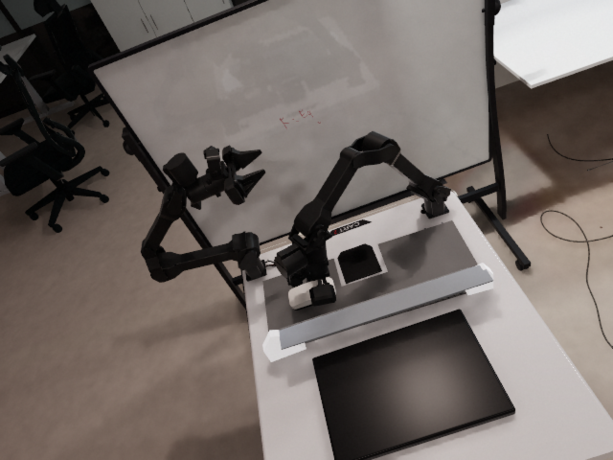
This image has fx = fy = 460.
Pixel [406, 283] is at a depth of 1.2 metres.
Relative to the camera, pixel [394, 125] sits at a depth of 1.6 metres.
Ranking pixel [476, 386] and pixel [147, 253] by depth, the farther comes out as pixel [147, 253].
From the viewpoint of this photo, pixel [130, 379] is 2.2 metres away.
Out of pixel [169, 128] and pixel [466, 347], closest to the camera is pixel [466, 347].
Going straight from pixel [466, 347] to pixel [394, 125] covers 0.9 metres.
